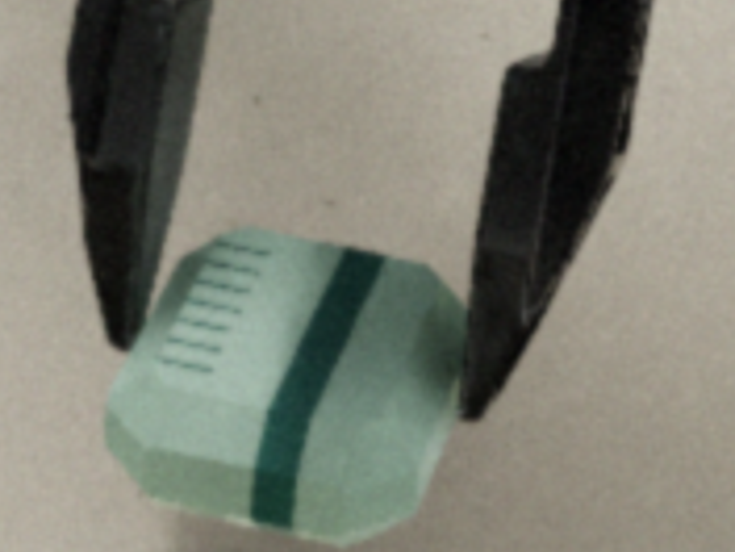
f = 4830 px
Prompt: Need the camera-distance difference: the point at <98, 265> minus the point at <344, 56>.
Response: -15.5 cm

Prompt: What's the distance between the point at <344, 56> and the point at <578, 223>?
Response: 17.2 cm

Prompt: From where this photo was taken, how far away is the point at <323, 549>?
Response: 74.0 cm

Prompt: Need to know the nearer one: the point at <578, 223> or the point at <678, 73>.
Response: the point at <578, 223>

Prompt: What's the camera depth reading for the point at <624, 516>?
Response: 75.2 cm

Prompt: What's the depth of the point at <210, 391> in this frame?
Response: 67.4 cm

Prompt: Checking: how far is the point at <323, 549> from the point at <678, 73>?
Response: 14.4 cm

